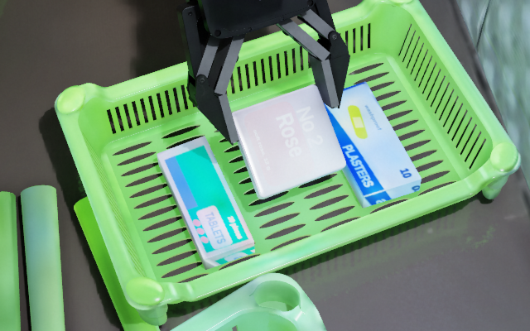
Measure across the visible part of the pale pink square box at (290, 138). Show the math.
Real span ≈ 7.2 cm
Edge pixels: (242, 157), (331, 124)
Apparent span = √((331 - 242)² + (157 - 124)²) = 95 px
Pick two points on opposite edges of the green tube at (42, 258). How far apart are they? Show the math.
Real span ≈ 2.5 cm
Edge pixels: (25, 259), (60, 257)
Apparent span = √((60 - 25)² + (259 - 257)²) = 35 px
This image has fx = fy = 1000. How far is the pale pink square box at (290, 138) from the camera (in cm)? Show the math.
Depth = focal length × real span / apparent span = 1000 × 7.2 / 95 = 75.8 cm
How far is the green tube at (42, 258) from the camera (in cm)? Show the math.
Depth = focal length × real span / apparent span = 1000 × 2.5 / 35 = 71.4 cm
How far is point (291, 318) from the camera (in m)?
0.495
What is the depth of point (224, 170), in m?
0.786
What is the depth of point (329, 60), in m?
0.719
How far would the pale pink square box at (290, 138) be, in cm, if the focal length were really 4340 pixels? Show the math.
Depth = focal length × real span / apparent span = 4340 × 7.2 / 95 = 328.9 cm
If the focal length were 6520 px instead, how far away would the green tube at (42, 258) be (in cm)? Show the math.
Depth = focal length × real span / apparent span = 6520 × 2.5 / 35 = 465.7 cm
